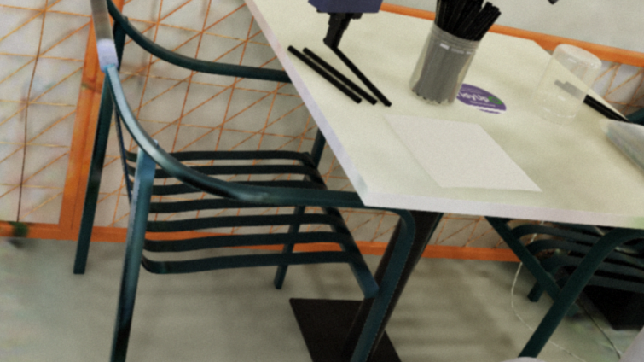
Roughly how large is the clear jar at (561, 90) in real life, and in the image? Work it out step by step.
True size ~ 15.5 cm
Edge pixels: (547, 119), (582, 49)
Size in the image = sqrt((582 - 547)**2 + (119 - 49)**2) = 78 px
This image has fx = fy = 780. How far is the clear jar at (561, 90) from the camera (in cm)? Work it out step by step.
Depth = focal length * true size / size in the image = 780 * 15.5 / 78 = 155.0 cm
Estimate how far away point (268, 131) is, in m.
2.025
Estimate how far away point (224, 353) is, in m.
1.824
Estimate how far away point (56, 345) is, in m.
1.694
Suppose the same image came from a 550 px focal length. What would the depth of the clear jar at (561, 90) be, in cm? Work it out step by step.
Depth = focal length * true size / size in the image = 550 * 15.5 / 78 = 109.3 cm
